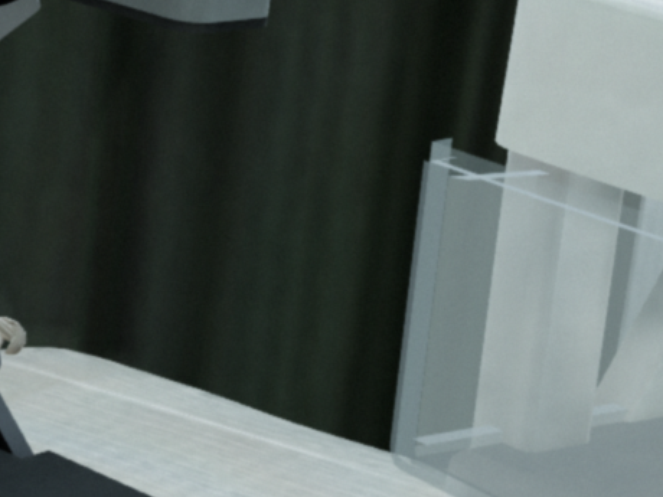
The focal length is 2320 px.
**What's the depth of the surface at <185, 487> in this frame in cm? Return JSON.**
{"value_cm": 74.2}

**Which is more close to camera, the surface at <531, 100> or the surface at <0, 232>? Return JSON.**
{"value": "surface at <531, 100>"}

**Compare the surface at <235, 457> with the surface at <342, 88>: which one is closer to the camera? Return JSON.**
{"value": "surface at <235, 457>"}

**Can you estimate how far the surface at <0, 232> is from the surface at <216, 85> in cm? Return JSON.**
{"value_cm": 11.4}

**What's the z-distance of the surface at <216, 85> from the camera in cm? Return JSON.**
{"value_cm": 100.3}

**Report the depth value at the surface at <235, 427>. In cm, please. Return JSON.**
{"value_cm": 82.4}

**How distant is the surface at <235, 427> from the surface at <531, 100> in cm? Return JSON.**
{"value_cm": 47.5}

